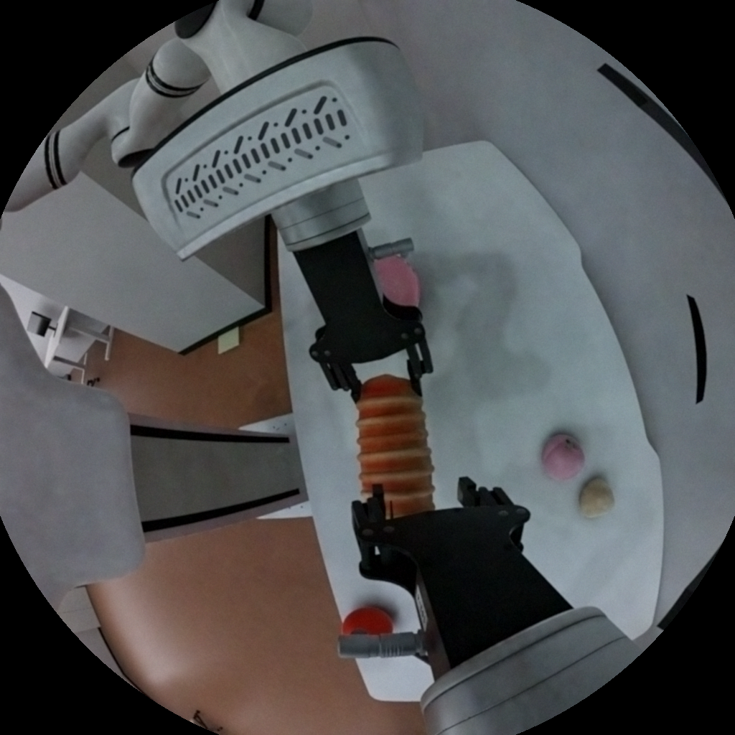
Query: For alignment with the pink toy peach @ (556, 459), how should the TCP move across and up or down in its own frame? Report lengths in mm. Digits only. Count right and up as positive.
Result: [208, -24]
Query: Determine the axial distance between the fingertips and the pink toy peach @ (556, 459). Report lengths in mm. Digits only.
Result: 99
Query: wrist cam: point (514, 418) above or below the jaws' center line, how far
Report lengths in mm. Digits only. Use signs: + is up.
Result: 24
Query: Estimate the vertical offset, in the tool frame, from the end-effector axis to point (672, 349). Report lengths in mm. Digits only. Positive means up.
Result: 117
